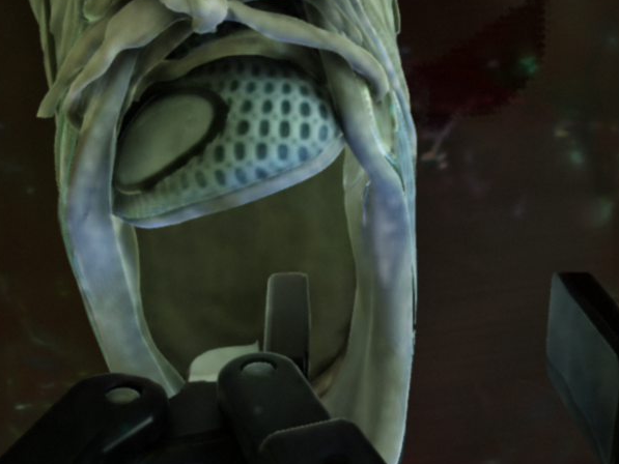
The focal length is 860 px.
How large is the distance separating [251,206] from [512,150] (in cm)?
8.8

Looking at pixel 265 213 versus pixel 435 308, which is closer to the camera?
pixel 265 213

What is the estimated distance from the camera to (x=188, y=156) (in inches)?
6.00

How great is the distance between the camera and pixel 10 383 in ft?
0.958

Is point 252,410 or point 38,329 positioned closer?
point 252,410

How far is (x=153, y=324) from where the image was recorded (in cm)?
23.9

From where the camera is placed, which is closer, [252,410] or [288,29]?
[252,410]

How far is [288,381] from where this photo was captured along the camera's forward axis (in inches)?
4.63

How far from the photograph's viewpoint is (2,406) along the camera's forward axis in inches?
11.60

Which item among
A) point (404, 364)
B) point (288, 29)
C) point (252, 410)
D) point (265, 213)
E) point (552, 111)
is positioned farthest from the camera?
point (552, 111)

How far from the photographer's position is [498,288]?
287 millimetres

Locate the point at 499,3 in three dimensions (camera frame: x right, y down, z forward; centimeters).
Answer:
(5.7, -6.9, 25.8)

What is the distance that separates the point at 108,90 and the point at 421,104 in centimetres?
13.3

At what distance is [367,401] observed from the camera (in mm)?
196

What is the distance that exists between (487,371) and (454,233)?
0.170ft

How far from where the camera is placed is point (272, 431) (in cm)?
10.6

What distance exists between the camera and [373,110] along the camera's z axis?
15.7cm

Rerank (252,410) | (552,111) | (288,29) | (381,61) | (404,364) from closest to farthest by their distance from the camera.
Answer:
1. (252,410)
2. (288,29)
3. (381,61)
4. (404,364)
5. (552,111)

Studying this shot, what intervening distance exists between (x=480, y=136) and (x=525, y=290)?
5.5 cm

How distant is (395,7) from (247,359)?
0.104 m

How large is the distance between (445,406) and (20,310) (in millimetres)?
149

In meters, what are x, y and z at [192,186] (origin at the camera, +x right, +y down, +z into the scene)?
(-0.021, -0.008, 0.153)

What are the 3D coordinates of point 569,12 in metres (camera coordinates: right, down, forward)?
(0.079, -0.066, 0.260)
